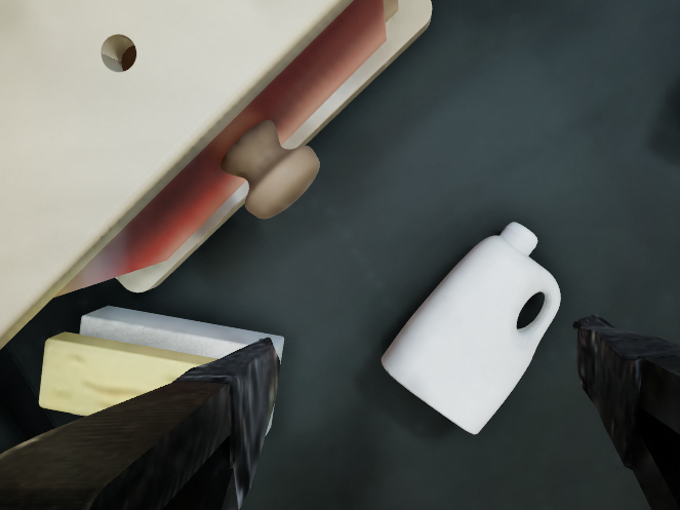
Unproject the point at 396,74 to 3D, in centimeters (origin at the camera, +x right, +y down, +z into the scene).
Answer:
(2.0, -6.6, 23.3)

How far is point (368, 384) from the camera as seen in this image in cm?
24.6

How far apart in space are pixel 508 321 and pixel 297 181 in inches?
3.52

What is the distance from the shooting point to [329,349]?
24.6 centimetres

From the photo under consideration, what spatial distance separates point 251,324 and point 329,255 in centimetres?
4.0

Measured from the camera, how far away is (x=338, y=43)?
0.174 metres

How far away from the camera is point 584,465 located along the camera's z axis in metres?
0.241

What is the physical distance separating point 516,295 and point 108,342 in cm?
14.1

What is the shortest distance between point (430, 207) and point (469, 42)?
0.061 m

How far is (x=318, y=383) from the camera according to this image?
0.814ft

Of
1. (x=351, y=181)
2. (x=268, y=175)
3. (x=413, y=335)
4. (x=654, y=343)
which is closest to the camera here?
(x=654, y=343)

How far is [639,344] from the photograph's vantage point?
0.390ft

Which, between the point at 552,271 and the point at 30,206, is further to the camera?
the point at 552,271

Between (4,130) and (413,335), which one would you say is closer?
(4,130)

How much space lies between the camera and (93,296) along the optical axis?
0.831ft

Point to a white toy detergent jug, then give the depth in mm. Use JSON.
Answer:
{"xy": [472, 324], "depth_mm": 214}

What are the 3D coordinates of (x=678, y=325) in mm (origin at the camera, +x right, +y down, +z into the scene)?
(124, 26, 233)

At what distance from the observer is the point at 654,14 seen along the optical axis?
223 millimetres
